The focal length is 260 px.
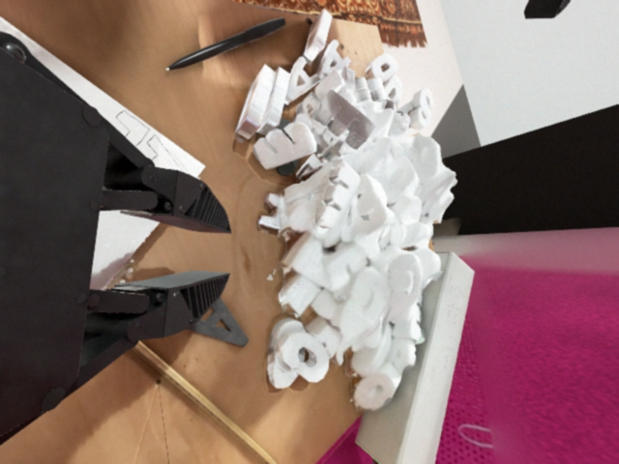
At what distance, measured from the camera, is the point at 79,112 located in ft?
0.213

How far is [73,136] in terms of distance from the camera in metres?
0.064

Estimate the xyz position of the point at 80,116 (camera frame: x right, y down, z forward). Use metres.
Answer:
(-0.058, -0.029, 0.065)

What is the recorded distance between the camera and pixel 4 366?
0.173 ft

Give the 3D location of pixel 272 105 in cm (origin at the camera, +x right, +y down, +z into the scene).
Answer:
(-3.6, -12.4, 25.2)

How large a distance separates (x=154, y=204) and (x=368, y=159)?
23.6 cm

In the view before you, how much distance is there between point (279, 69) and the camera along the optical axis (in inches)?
10.20

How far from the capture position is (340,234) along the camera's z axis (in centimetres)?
26.6

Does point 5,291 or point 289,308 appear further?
point 289,308

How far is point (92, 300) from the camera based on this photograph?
0.265ft

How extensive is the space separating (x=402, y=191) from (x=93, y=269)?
0.967 ft

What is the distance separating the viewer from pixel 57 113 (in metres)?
0.060

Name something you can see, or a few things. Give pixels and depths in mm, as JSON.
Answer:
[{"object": "black pen", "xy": [280, 22], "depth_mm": 288}]

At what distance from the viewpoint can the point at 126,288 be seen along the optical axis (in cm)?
11.2

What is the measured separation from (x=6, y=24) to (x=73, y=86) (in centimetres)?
4.3

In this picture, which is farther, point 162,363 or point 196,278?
point 162,363

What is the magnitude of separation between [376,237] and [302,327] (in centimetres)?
12.3

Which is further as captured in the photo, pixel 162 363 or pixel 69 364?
pixel 162 363
